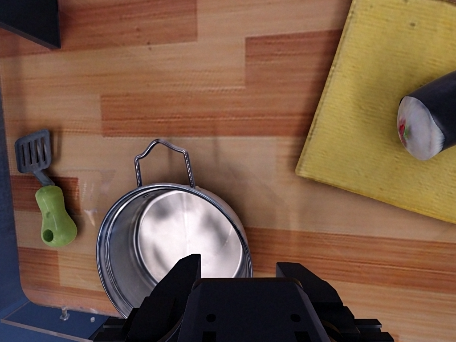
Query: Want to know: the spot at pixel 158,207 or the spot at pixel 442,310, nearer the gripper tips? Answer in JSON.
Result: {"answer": "spot at pixel 158,207"}
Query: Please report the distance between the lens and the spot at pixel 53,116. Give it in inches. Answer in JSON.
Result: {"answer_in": 7.3}
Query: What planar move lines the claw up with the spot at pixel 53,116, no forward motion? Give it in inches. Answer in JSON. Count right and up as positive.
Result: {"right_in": -5.4, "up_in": 3.5}
